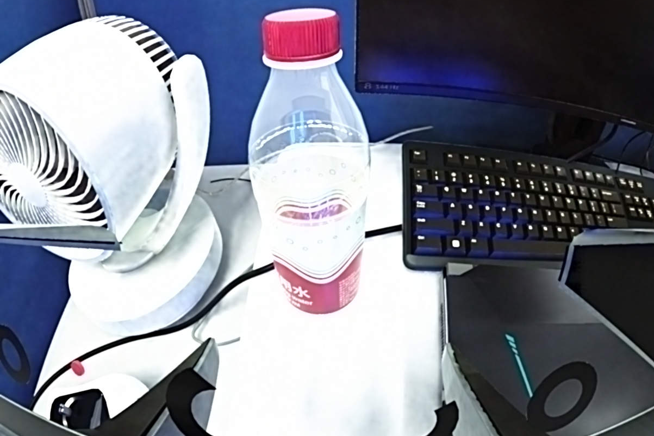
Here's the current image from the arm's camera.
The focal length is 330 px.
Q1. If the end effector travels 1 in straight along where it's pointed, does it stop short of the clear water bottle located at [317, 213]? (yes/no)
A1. yes

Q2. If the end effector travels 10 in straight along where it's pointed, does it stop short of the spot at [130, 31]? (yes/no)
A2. no

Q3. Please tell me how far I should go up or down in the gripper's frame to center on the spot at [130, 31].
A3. up: 5.8 in

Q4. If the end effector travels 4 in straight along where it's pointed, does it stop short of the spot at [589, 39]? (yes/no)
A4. yes

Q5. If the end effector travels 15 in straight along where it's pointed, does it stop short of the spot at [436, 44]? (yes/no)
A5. no

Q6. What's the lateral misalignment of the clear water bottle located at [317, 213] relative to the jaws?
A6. left: 0.3 in

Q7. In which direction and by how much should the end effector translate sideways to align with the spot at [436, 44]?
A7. right: 3.1 in

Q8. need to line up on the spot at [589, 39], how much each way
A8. right: 8.9 in, up: 5.9 in

